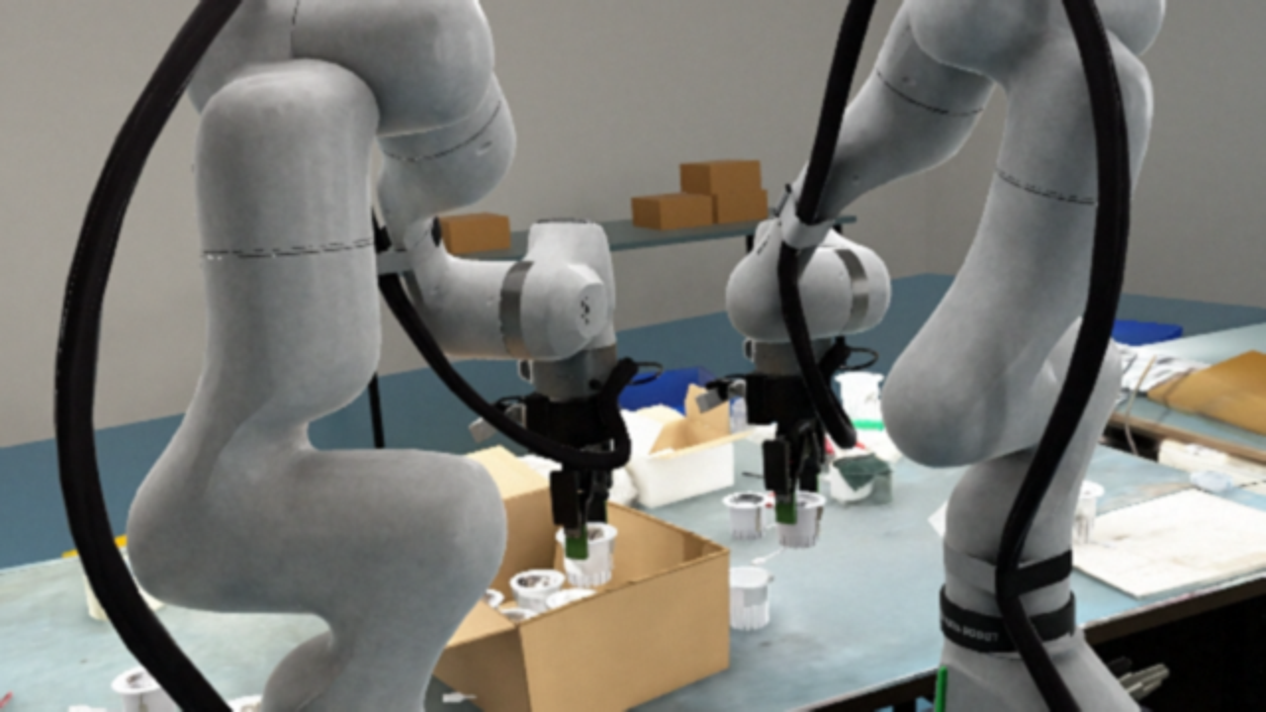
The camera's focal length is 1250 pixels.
the cup est. width ... 0.09 metres.
the white board @ <1219, 529> distance from viewpoint ... 1.65 metres.
straight-line distance the led fixture @ <602, 538> to the cup @ <865, 489> ... 0.64 metres.
measured distance the white led fixture @ <804, 533> to the white board @ <1219, 529> ... 0.61 metres.
